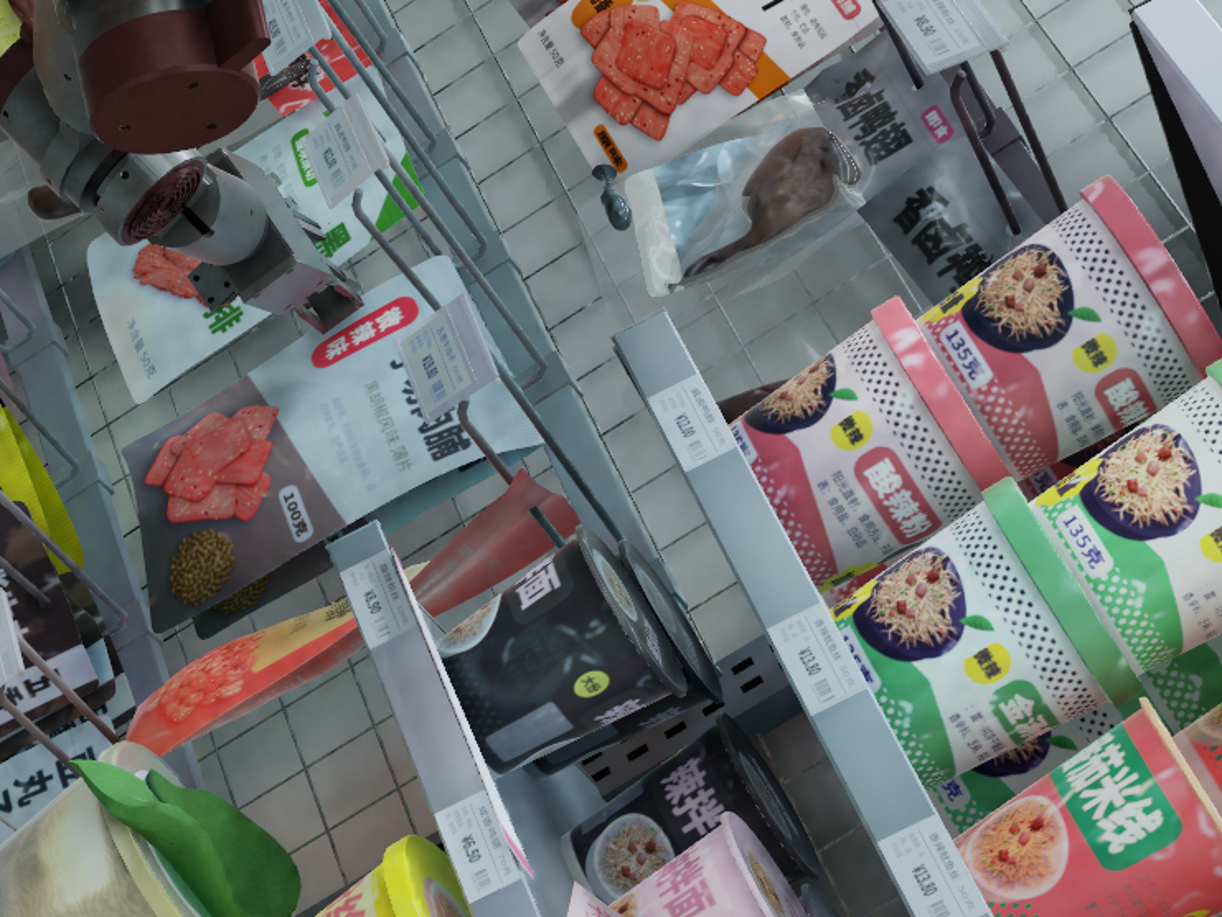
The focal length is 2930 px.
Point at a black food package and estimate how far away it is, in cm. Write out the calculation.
Location: (582, 614)
Endpoints: (522, 577), (590, 732)
Span in pixels = sqrt((590 - 522)**2 + (732 - 577)**2) = 169 px
Actual span ~ 8.1 cm
Depth = focal length * actual span / span in pixels = 2930 * 8.1 / 169 = 140.4 cm
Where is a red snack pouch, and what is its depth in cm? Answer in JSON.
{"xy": [320, 634], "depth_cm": 153.7}
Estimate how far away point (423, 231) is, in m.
1.806
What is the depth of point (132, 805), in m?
1.395
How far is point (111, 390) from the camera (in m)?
2.053
